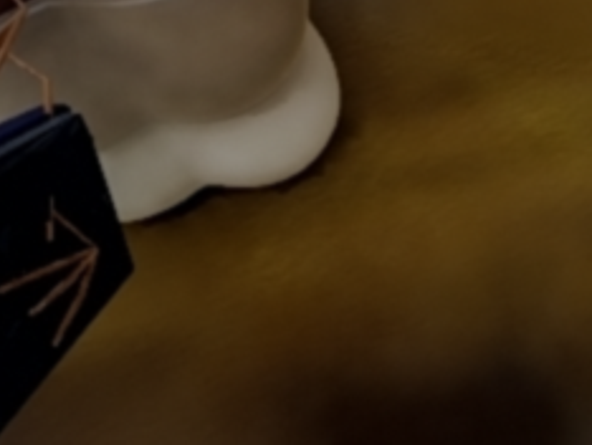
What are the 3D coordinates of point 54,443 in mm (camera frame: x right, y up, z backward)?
(-69, -67, -178)

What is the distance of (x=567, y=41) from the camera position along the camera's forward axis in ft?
0.62

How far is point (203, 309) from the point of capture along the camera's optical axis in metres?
0.18

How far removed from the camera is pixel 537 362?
0.15 meters

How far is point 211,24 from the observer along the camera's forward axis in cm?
12.3

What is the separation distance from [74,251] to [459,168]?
129 millimetres

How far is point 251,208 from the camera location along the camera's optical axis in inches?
7.58

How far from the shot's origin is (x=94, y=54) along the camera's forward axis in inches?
5.08

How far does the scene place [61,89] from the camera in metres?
0.13

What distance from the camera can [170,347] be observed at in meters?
0.18

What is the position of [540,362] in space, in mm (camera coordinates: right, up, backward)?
(72, -41, -151)

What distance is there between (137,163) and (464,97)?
0.10m

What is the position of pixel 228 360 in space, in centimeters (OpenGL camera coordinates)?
(-1.9, -4.3, -17.5)

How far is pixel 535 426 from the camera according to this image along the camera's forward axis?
0.14m
